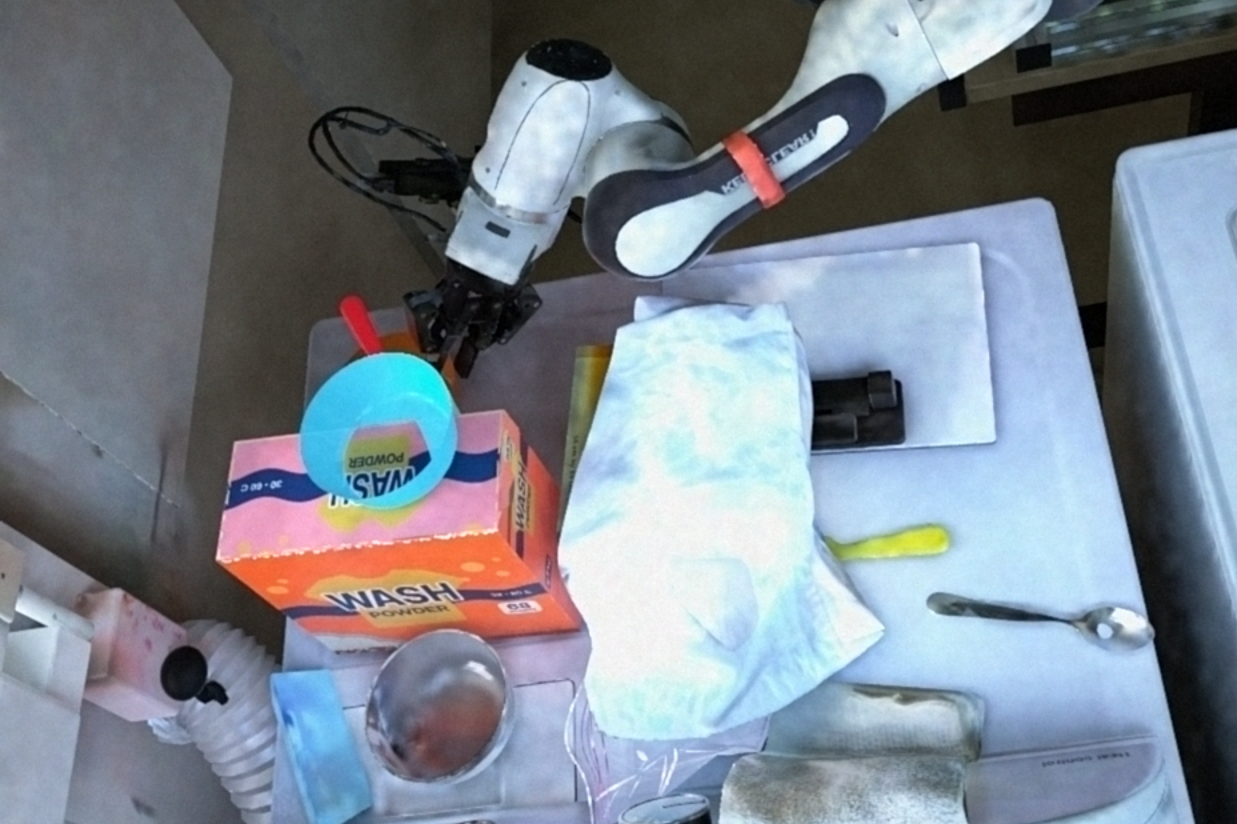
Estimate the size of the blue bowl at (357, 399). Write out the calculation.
Actual size ≈ 11.9 cm
Opposite edges: (378, 354), (378, 508)
Size in pixels = 508 − 354 = 154 px
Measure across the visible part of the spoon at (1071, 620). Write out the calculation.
Actual size ≈ 17.3 cm
Opposite edges: (931, 593), (1152, 637)
Size in pixels = √((1152 − 931)² + (637 − 593)²) = 225 px
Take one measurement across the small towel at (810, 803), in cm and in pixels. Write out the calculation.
Actual size ≈ 16.4 cm
Opposite edges: (721, 797), (967, 815)
Size in pixels = √((967 − 721)² + (815 − 797)²) = 247 px
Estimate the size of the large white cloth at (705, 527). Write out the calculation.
Actual size ≈ 34.5 cm
Opposite edges: (654, 294), (749, 722)
Size in pixels = √((749 − 654)² + (722 − 294)²) = 438 px
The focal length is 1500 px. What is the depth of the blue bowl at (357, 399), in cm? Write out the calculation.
Distance = focal length × actual size ÷ size in pixels = 1500 × 11.9 ÷ 154 = 115.9 cm
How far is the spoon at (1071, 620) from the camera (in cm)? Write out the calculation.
Distance = focal length × actual size ÷ size in pixels = 1500 × 17.3 ÷ 225 = 115.3 cm
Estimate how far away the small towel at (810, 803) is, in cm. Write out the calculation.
Distance = focal length × actual size ÷ size in pixels = 1500 × 16.4 ÷ 247 = 99.6 cm
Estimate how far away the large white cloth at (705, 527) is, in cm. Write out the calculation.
Distance = focal length × actual size ÷ size in pixels = 1500 × 34.5 ÷ 438 = 118.2 cm
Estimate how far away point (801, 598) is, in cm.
121.4
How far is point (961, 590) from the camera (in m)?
1.220
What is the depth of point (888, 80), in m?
1.178
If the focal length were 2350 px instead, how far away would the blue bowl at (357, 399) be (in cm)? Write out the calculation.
Distance = focal length × actual size ÷ size in pixels = 2350 × 11.9 ÷ 154 = 181.6 cm
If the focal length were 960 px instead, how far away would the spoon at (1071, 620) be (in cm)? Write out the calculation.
Distance = focal length × actual size ÷ size in pixels = 960 × 17.3 ÷ 225 = 73.8 cm
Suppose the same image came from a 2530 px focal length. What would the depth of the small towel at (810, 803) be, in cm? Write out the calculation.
Distance = focal length × actual size ÷ size in pixels = 2530 × 16.4 ÷ 247 = 168.0 cm
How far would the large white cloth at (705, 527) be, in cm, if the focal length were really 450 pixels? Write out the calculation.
Distance = focal length × actual size ÷ size in pixels = 450 × 34.5 ÷ 438 = 35.4 cm
